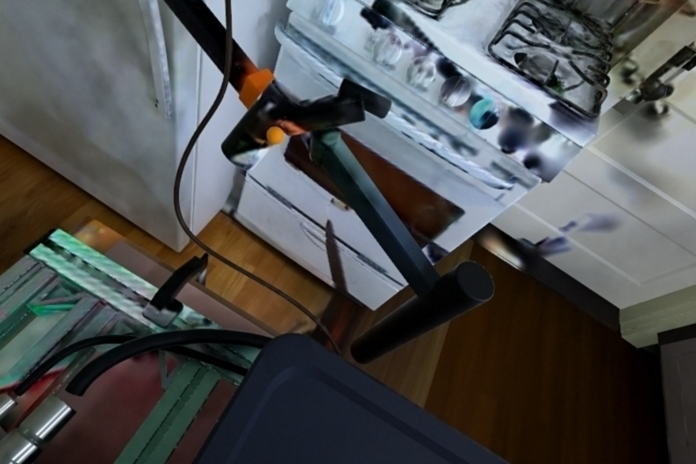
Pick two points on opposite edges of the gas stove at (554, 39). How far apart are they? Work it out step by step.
Real span: about 23.6 cm
Endpoints: (510, 12), (607, 73)
Span in the image = sqrt((607 - 510)^2 + (73 - 12)^2) = 115 px
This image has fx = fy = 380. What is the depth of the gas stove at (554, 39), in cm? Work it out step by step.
Distance from the camera = focal length * real span / span in the image = 380 * 23.6 / 115 = 78.0 cm
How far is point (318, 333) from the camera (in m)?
1.257
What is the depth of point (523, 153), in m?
0.697
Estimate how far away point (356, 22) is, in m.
0.706
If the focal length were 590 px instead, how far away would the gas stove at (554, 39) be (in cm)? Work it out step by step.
Distance from the camera = focal length * real span / span in the image = 590 * 23.6 / 115 = 121.1 cm
